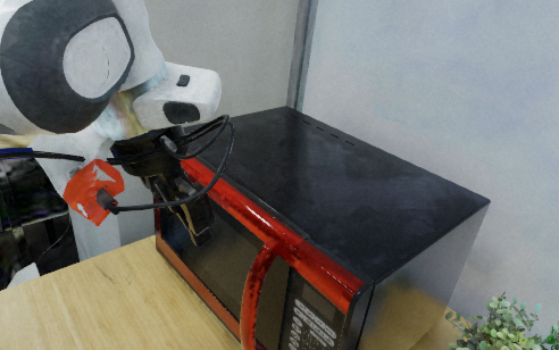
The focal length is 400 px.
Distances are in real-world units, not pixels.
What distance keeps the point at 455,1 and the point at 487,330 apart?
540mm

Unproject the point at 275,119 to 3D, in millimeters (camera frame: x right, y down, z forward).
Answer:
(-8, -117, 851)

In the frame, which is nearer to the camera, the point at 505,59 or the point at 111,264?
the point at 505,59

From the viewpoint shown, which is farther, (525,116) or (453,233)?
(525,116)

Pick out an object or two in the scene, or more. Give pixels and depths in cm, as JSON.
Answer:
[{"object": "green plant", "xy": [501, 346], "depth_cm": 51.8}]

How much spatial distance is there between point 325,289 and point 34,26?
0.37 metres

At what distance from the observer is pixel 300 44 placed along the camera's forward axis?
0.99 meters

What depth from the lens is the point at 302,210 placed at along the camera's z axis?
1.830 ft

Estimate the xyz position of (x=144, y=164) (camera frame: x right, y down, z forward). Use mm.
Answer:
(-136, -11, 405)

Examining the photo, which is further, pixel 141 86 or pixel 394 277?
pixel 394 277

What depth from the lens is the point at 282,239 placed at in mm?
511

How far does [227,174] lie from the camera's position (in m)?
0.63

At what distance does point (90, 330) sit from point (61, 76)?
59.7 centimetres

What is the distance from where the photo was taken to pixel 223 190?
1.949 feet

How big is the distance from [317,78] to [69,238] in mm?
1746

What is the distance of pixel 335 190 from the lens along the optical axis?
61.7cm

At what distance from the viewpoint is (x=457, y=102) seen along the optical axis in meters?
0.75

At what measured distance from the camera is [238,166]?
65.2 cm
